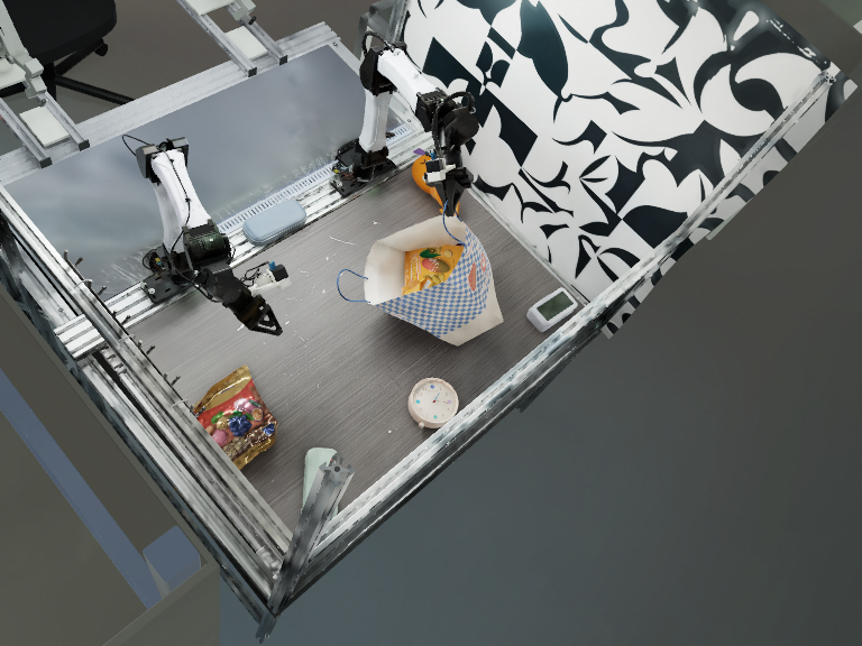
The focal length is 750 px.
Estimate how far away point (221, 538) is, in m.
1.692
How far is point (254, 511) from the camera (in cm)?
125.6
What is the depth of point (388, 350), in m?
1.970
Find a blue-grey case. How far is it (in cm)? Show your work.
Position in the image: (286, 217)
Endpoints: (244, 236), (302, 207)
Size in the image = √((302 − 244)² + (236 − 207)²) = 65 px
Physical size ≈ 17.8 cm
Depth = focal length × physical size / size in the image = 750 × 17.8 / 65 = 205.4 cm
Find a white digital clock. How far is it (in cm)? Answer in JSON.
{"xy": [547, 306], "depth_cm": 210.2}
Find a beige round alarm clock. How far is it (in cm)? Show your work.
Position in the image: (431, 404)
Endpoints: (433, 378), (433, 428)
Size in the image = 428 − 378 = 50 px
Physical size ≈ 13.0 cm
Depth = focal length × physical size / size in the image = 750 × 13.0 / 50 = 195.0 cm
